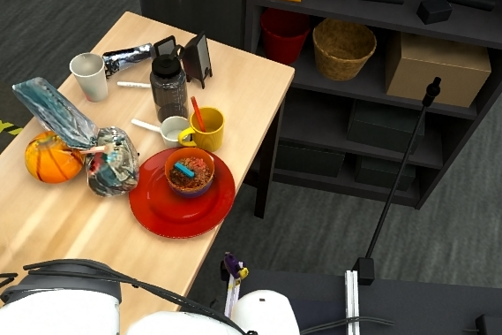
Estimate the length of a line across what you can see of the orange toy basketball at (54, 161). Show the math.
Real size ~ 13.0 cm
Edge pixels: (28, 144), (75, 175)
Size in pixels = sqrt((75 - 28)**2 + (175 - 144)**2) = 56 px
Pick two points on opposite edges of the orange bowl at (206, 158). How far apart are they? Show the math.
Real size ~ 12.2 cm
Edge pixels: (165, 168), (214, 168)
Size in pixels = 214 - 165 = 49 px
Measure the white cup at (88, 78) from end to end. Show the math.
Real size ~ 14.0 cm
Edge pixels: (85, 53), (91, 102)
Size in pixels = sqrt((91 - 85)**2 + (102 - 53)**2) = 49 px
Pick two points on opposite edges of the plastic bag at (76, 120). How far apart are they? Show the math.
Real size ~ 34.6 cm
Edge pixels: (42, 77), (131, 190)
Size in pixels = sqrt((131 - 42)**2 + (190 - 77)**2) = 144 px
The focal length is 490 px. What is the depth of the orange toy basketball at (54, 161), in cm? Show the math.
Depth = focal length * real size / size in pixels = 490 * 13.0 / 56 = 113.8 cm
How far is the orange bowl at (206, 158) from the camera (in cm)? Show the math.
Depth = focal length * real size / size in pixels = 490 * 12.2 / 49 = 122.0 cm
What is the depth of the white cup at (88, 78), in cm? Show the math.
Depth = focal length * real size / size in pixels = 490 * 14.0 / 49 = 140.0 cm
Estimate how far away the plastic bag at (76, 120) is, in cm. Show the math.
Depth = focal length * real size / size in pixels = 490 * 34.6 / 144 = 117.7 cm
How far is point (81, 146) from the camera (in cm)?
116.7
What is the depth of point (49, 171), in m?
1.159
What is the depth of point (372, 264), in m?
1.180
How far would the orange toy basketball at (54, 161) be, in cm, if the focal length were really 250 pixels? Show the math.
Depth = focal length * real size / size in pixels = 250 * 13.0 / 56 = 58.0 cm
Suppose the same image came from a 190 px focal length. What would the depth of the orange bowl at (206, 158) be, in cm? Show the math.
Depth = focal length * real size / size in pixels = 190 * 12.2 / 49 = 47.3 cm
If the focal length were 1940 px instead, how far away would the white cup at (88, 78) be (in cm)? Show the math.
Depth = focal length * real size / size in pixels = 1940 * 14.0 / 49 = 554.3 cm
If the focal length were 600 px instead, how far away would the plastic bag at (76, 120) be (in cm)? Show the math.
Depth = focal length * real size / size in pixels = 600 * 34.6 / 144 = 144.2 cm
